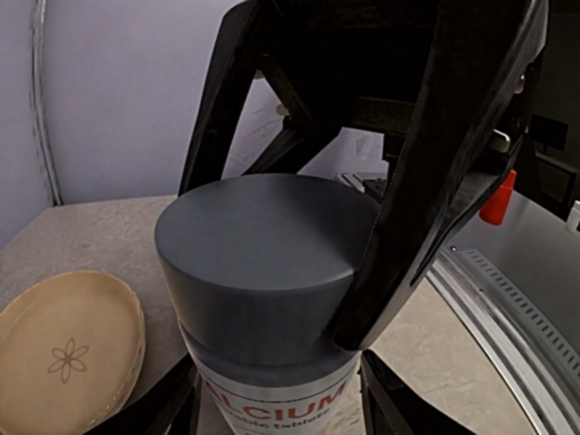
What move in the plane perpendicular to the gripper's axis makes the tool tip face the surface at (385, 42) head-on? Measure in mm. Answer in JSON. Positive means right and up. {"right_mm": 34, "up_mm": 113}
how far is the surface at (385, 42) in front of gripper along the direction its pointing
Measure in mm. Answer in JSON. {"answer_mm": 22}
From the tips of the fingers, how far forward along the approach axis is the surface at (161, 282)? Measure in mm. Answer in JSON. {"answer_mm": 151}
